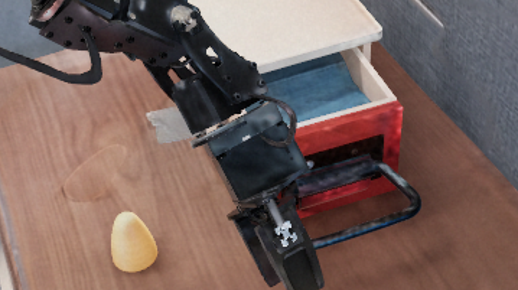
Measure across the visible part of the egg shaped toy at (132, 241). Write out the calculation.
Actual span ≈ 3.2 cm
Endpoints: (111, 241), (154, 241)
Apparent span = 154 − 111 = 43 px
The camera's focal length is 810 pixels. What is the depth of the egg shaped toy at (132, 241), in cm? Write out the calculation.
Distance from the camera = focal length × actual span ÷ apparent span = 810 × 3.2 ÷ 43 = 60.3 cm
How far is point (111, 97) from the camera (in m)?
0.764
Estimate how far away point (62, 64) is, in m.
0.809
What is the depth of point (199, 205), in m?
0.655
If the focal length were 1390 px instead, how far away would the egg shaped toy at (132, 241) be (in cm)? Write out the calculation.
Distance from the camera = focal length × actual span ÷ apparent span = 1390 × 3.2 ÷ 43 = 103.4 cm
